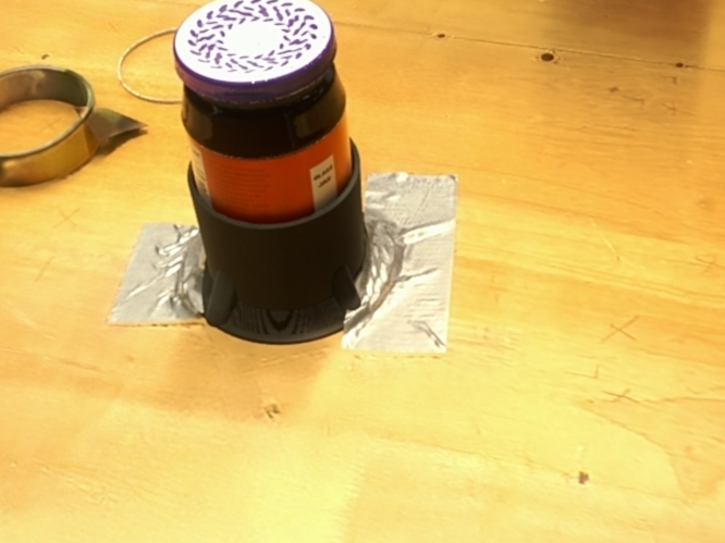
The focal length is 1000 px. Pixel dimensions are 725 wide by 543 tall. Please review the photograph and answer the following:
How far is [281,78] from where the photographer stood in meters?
0.389

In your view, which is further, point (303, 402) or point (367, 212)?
point (367, 212)

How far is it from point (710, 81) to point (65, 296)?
0.388m

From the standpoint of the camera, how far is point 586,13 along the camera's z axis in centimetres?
65.2

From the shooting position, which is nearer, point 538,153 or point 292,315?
point 292,315

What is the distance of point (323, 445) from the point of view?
43.2cm

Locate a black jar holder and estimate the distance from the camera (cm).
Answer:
(270, 300), 47.0 cm

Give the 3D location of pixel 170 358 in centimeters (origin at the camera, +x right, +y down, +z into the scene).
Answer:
(-9.1, 4.1, 47.0)

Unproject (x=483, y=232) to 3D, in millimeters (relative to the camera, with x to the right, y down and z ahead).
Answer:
(63, -20, 518)

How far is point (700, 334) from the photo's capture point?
0.464 m

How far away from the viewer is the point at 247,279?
0.461 meters

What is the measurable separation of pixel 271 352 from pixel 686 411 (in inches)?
7.45

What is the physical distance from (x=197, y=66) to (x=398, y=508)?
0.643ft

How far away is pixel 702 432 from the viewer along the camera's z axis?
0.427 m

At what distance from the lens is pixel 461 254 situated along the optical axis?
508mm

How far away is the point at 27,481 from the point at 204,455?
3.02 inches

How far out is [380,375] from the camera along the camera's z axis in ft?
1.498
